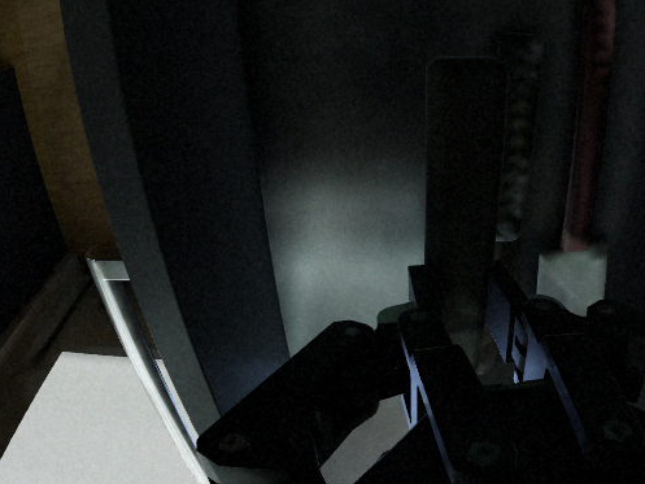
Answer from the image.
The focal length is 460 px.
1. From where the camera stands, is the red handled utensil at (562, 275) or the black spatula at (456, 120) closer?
black spatula
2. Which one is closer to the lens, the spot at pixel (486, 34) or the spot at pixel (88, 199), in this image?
spot at pixel (486, 34)
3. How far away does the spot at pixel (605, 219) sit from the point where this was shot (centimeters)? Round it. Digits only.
27
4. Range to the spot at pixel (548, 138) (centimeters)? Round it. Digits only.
25
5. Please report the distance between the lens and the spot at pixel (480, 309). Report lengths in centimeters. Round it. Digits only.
16
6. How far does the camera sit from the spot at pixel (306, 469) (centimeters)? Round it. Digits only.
8
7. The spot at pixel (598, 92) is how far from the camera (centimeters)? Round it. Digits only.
22
